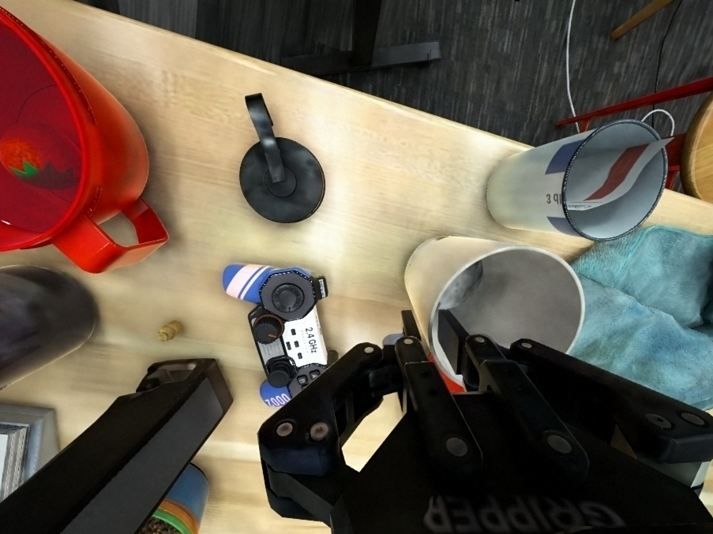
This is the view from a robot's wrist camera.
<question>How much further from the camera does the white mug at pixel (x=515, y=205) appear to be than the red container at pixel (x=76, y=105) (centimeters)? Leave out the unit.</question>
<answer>4.7</answer>
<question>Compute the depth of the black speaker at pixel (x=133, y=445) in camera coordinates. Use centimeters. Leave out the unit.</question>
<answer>19.2</answer>
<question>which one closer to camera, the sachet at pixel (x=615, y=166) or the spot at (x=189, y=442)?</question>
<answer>sachet at pixel (x=615, y=166)</answer>
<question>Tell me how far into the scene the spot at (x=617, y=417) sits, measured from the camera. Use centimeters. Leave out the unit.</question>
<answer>7.4</answer>
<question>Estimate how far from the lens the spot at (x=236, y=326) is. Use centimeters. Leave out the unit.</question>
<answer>27.7</answer>
